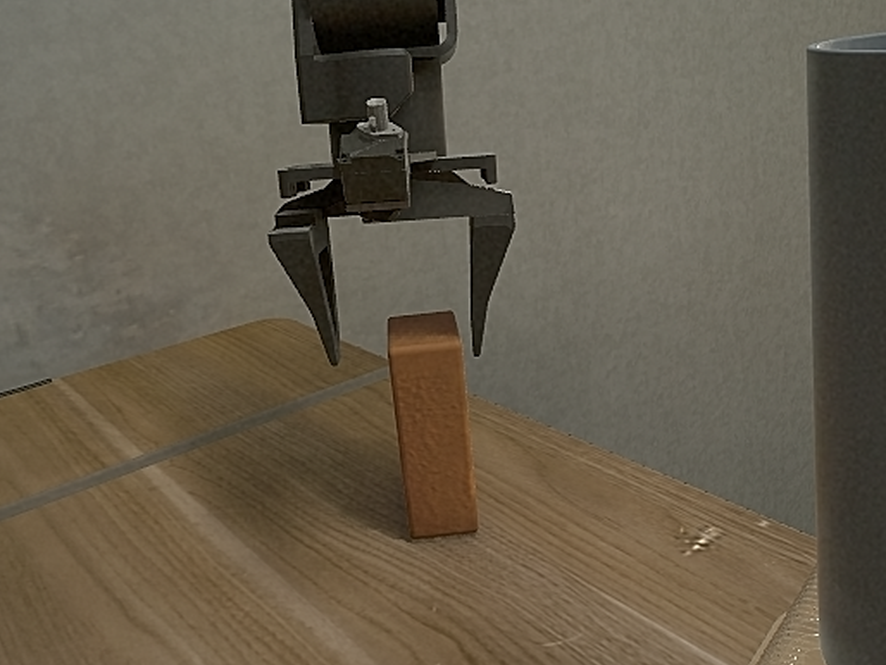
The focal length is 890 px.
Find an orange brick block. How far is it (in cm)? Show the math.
Position in the image: (440, 438)
Endpoints: (420, 313), (445, 535)
Size in the image = sqrt((445 - 420)**2 + (535 - 313)**2) = 223 px
Real size ~ 11.8 cm
Depth = focal length * real size / size in the image = 890 * 11.8 / 223 = 47.1 cm
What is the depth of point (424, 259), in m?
0.997
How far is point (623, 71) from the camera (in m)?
1.135
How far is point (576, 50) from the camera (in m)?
1.081
